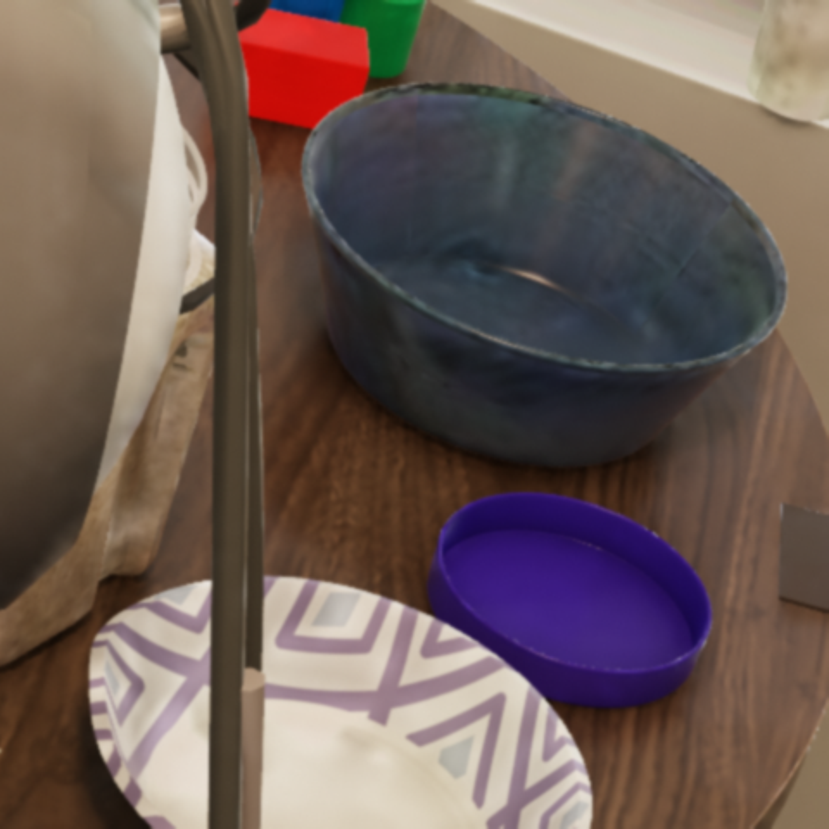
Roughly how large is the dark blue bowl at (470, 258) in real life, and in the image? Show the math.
True size ≈ 16.4 cm
Edge pixels: (309, 206), (745, 352)
Apparent size = √((745 - 309)² + (352 - 206)²) = 460 px
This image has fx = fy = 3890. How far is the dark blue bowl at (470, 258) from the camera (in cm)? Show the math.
Distance = focal length · true size / apparent size = 3890 · 16.4 / 460 = 138.7 cm
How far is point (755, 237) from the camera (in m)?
1.374
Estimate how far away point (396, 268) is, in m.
1.410
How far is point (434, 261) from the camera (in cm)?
141.9
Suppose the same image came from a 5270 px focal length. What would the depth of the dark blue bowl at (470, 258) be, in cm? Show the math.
Distance = focal length · true size / apparent size = 5270 · 16.4 / 460 = 187.9 cm
